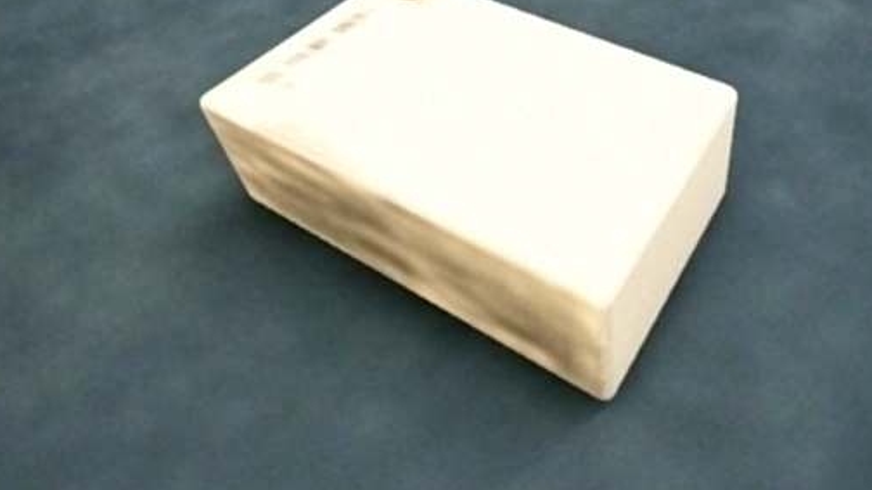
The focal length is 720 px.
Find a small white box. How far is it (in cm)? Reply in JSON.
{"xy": [552, 163], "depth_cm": 10.2}
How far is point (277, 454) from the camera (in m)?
0.10
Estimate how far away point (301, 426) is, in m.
0.10
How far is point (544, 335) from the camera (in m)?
0.10
